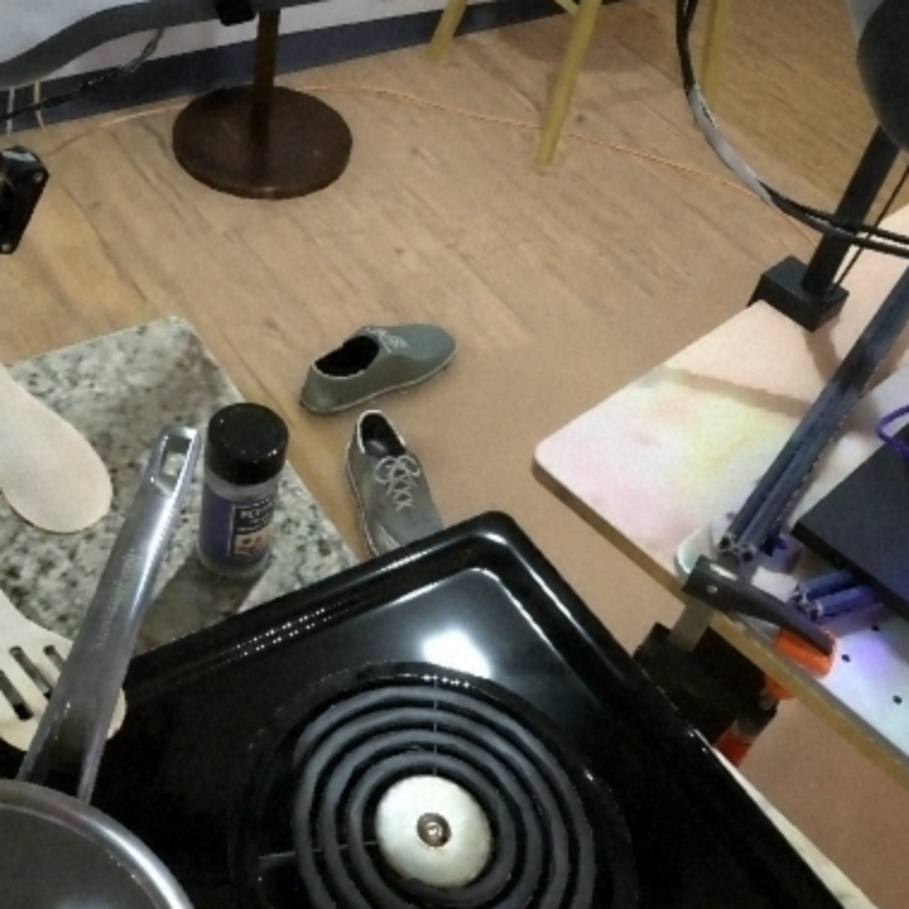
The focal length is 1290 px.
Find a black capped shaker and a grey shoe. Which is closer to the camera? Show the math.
Black capped shaker: at (231, 521), depth ≈ 71.7 cm
Grey shoe: at (372, 358), depth ≈ 207.0 cm
Compare the depths: 71.7 < 207.0
Closer to the camera: black capped shaker
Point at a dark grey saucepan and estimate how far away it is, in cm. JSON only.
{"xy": [77, 735], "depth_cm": 49.7}
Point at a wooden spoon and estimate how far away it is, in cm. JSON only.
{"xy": [32, 485], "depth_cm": 68.8}
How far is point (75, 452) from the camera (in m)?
0.710
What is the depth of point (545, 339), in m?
2.239
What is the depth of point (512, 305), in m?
2.299
